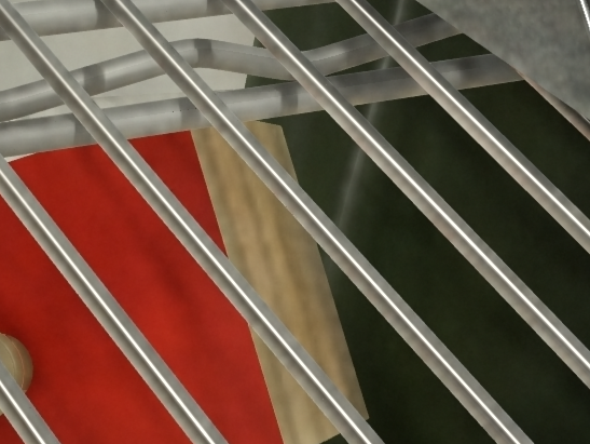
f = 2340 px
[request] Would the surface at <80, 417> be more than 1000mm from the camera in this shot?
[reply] No
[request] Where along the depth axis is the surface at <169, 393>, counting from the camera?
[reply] About 290mm
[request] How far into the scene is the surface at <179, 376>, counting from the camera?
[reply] About 566mm
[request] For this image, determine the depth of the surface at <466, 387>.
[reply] About 306mm
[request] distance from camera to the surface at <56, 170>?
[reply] About 572mm
